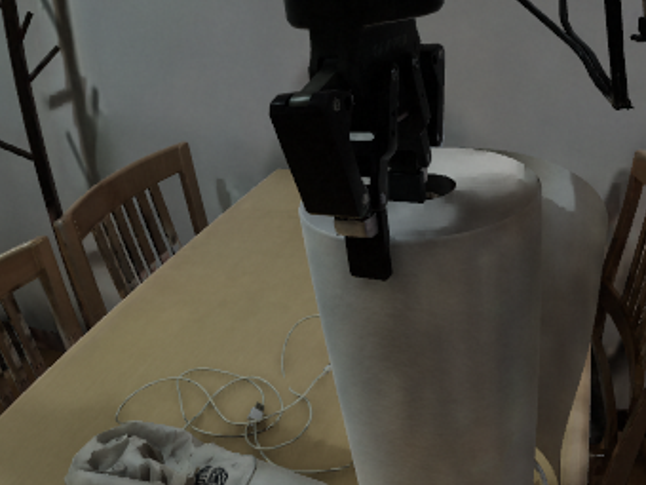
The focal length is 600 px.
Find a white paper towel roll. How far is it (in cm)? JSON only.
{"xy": [447, 388], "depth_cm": 33.4}
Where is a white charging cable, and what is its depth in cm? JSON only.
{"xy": [253, 417], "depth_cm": 67.2}
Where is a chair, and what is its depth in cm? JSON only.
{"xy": [86, 212], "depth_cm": 109.9}
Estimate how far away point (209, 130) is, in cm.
147.4
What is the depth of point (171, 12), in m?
1.340
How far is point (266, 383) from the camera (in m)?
0.737
